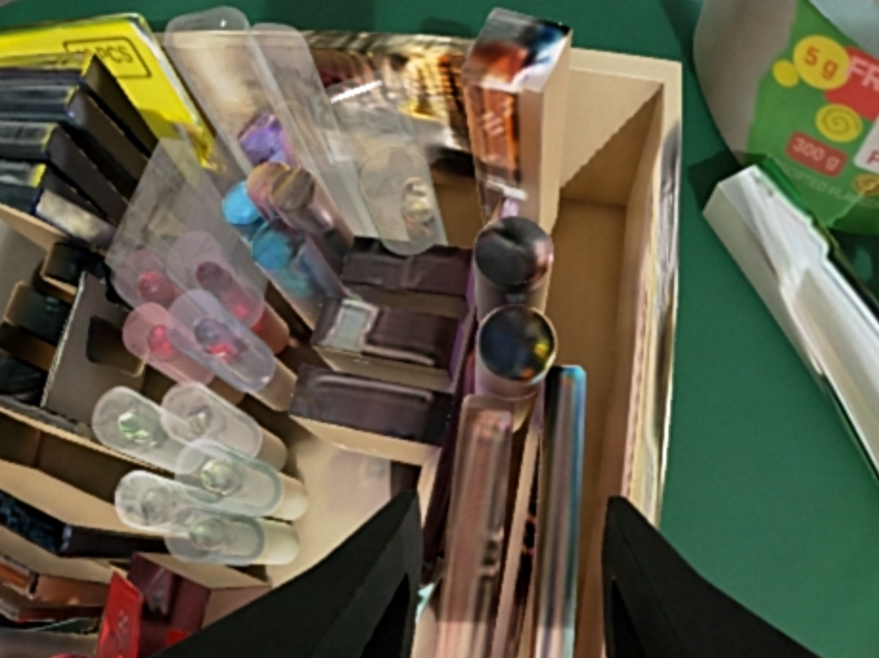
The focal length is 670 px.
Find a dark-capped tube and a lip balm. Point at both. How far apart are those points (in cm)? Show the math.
Dark-capped tube: pixel (516, 349), depth ≈ 15.3 cm
Lip balm: pixel (247, 358), depth ≈ 19.8 cm
Difference in the image plane ≈ 8.4 cm
Depth difference = 19.8 - 15.3 = 4.5 cm
Distance = √(difference in the image plane² + depth difference²) = √(8.4² + 4.5²) = 9.5 cm
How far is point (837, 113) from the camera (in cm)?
22.3
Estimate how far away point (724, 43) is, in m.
0.270
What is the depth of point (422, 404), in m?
0.196
